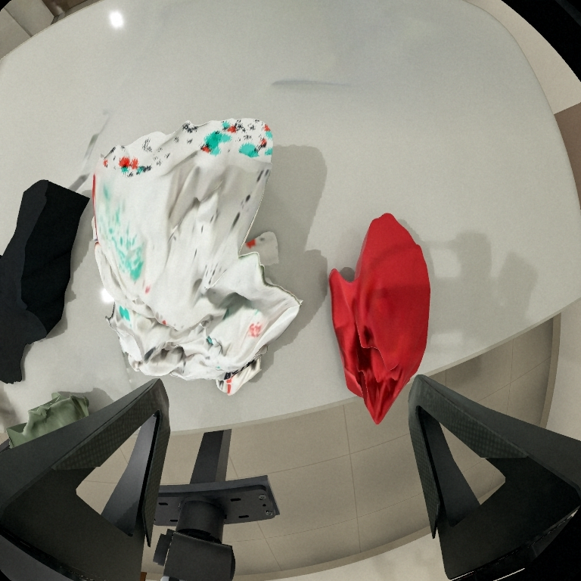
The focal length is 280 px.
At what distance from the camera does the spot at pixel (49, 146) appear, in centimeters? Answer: 30.0 cm
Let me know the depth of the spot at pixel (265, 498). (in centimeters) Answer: 30.1 cm
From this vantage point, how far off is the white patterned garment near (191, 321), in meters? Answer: 0.252 m
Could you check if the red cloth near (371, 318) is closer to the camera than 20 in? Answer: yes
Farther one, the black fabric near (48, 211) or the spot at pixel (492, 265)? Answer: the spot at pixel (492, 265)
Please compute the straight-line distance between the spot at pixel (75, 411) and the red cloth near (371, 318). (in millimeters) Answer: 427 mm
